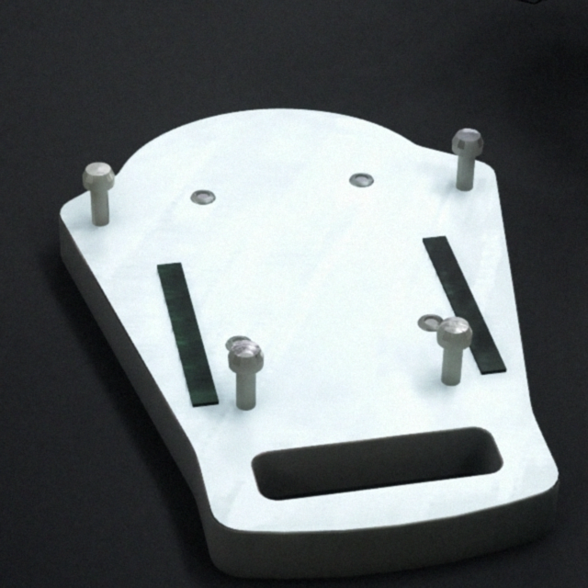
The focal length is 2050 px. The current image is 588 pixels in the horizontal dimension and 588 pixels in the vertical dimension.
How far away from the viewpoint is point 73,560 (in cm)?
72.6

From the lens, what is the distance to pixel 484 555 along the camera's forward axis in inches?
28.76

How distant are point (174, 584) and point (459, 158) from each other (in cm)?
24.9

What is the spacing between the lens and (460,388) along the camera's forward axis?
77.1 cm

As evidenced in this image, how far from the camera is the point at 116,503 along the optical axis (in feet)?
2.46

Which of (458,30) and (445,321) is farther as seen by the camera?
(458,30)

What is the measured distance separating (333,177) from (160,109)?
0.12m

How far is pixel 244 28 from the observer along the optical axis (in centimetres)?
103.9

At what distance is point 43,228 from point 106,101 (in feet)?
0.36

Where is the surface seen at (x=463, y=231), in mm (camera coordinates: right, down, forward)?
(71, -26, 856)

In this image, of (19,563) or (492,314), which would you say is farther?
(492,314)

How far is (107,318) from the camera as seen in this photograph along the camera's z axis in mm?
819

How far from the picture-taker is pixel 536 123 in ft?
3.18

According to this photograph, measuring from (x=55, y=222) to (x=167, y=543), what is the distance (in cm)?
21.1

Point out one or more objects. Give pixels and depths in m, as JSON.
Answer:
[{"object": "thick white plate", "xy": [311, 350], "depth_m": 0.789}]

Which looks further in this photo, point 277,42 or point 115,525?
point 277,42

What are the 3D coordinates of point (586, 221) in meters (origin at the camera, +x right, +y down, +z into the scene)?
(0.129, -0.032, 0.903)

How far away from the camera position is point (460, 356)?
765mm
